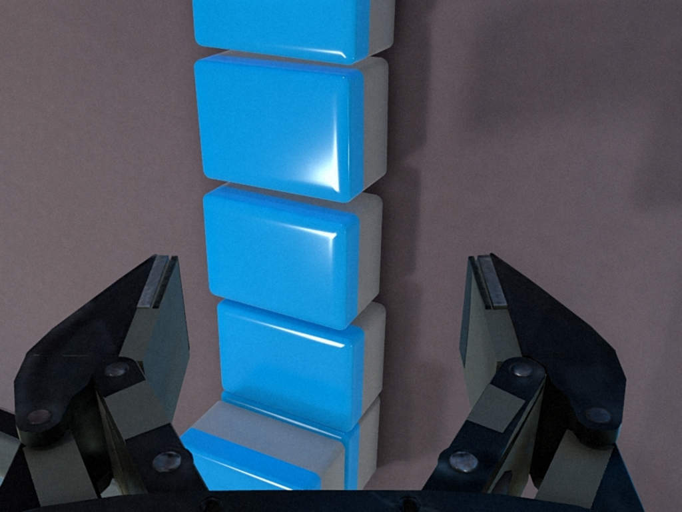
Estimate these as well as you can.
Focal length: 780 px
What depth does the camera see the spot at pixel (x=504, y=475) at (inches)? 5.1
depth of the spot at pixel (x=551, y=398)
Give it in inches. 5.4
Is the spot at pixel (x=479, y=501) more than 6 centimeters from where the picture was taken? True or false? true
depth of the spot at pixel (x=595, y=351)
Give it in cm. 14.4
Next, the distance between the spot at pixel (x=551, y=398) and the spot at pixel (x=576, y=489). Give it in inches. 0.8
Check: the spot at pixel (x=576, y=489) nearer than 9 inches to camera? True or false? true
